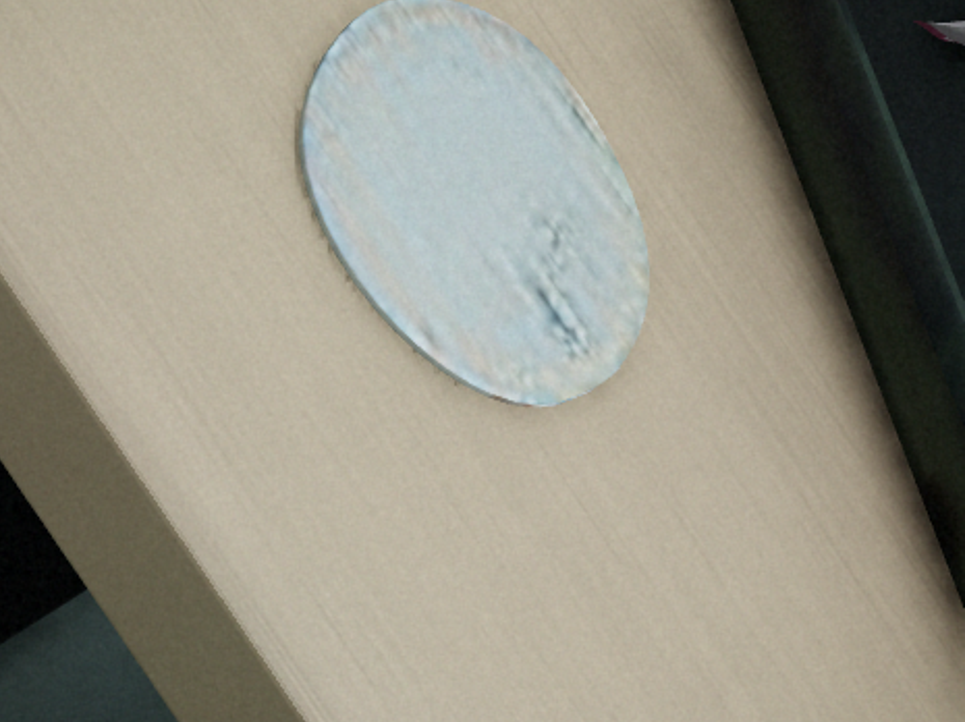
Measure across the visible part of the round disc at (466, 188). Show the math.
Physical size ≈ 7.4 cm
Edges: (354, 21), (597, 385)
Apparent size = sqrt((597 - 354)^2 + (385 - 21)^2) = 438 px
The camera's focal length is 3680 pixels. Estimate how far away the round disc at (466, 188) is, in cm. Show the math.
Distance from the camera = focal length * physical size / apparent size = 3680 * 7.4 / 438 = 62.2 cm
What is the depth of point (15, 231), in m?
0.557
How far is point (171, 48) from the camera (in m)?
0.595
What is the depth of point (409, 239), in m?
0.609
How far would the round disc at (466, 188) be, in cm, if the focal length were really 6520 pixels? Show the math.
Distance from the camera = focal length * physical size / apparent size = 6520 * 7.4 / 438 = 110.2 cm
